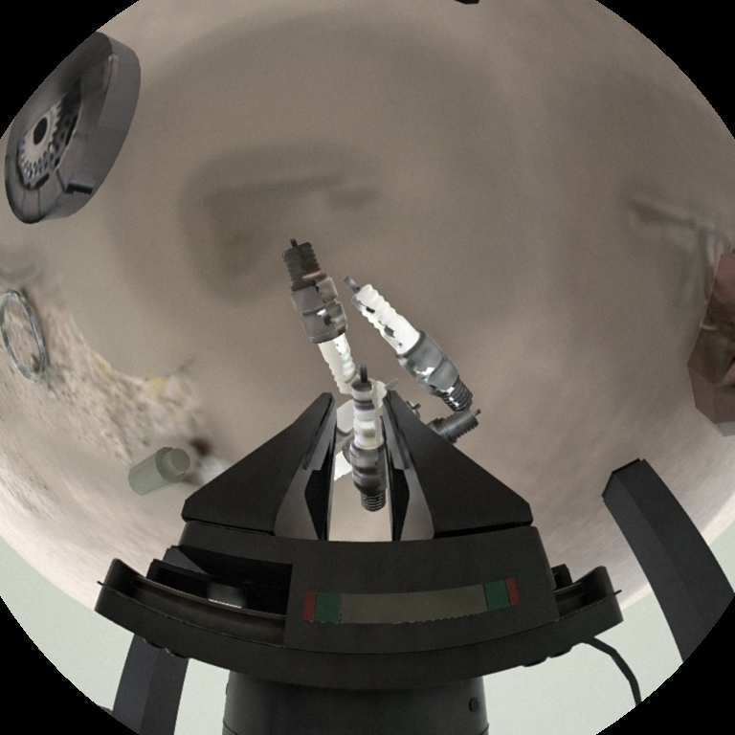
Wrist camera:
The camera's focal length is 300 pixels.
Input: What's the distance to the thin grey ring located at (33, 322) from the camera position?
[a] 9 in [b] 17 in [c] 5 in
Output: c
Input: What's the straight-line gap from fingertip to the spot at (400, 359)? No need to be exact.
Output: 1 in
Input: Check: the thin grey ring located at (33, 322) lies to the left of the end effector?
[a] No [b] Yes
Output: b
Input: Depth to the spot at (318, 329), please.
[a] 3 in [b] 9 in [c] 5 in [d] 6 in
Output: c
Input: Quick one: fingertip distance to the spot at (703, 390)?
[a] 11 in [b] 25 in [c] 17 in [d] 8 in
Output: a
